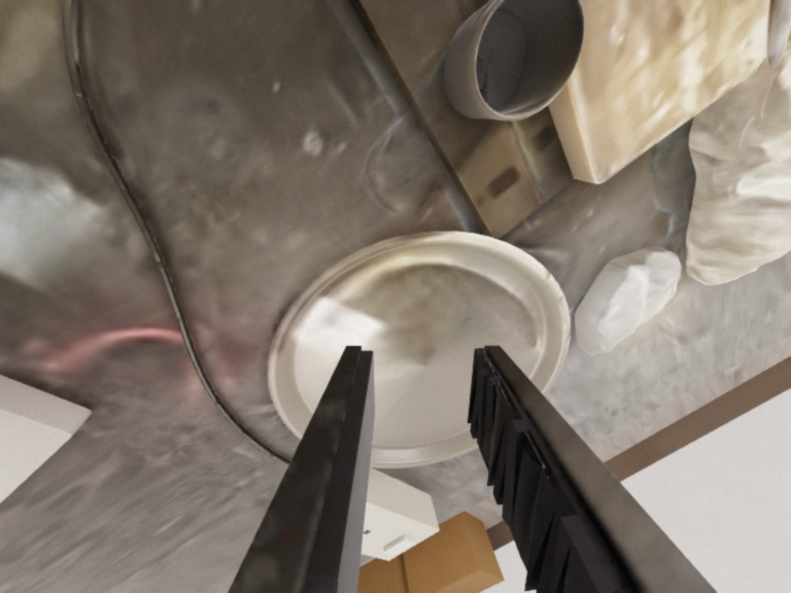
[INFO] vertical error from the tool axis to the black cord at (x=83, y=107), wrist view: Up: 89 millimeters.
[INFO] finger alignment to pixel (x=294, y=412): Left: 94 millimeters, then down: 124 millimeters.
[INFO] the crumpled bag at (x=640, y=278) distance from fingertips: 241 millimeters.
